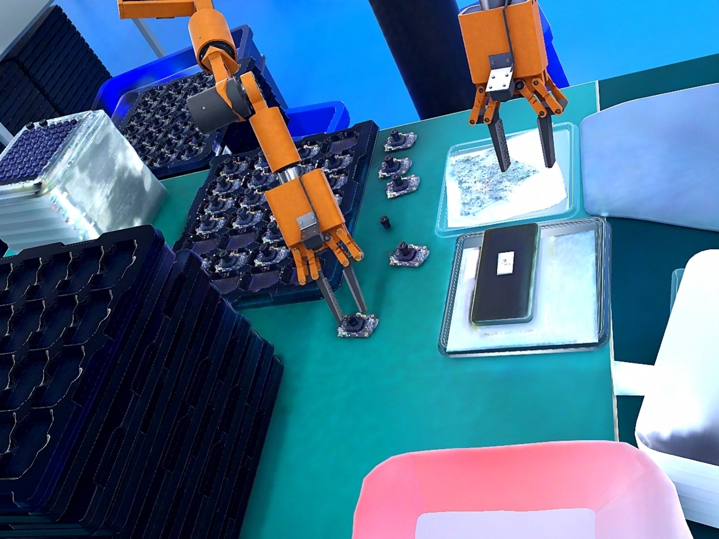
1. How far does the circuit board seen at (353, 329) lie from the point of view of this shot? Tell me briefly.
About 1056 mm from the camera.
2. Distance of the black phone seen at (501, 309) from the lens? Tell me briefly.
Depth: 953 mm.
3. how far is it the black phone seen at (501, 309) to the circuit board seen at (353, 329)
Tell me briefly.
217 mm
